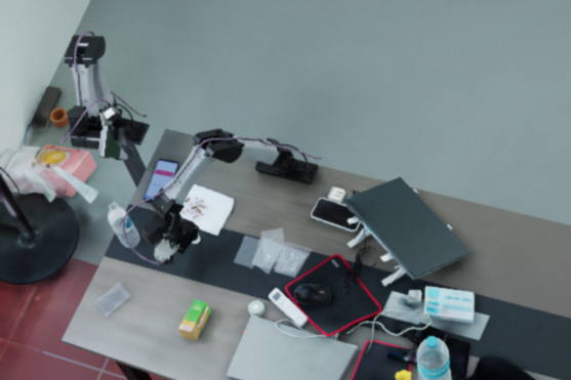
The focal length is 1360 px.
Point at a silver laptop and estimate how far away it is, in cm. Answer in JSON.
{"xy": [280, 363], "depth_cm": 400.1}
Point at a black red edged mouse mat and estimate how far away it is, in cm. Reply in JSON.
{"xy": [357, 304], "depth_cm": 408.3}
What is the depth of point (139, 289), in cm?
422.3
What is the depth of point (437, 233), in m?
4.114
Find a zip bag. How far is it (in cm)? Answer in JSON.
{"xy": [118, 292], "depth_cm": 421.6}
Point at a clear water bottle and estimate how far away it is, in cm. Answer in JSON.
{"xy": [438, 369], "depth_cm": 368.4}
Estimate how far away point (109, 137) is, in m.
4.151
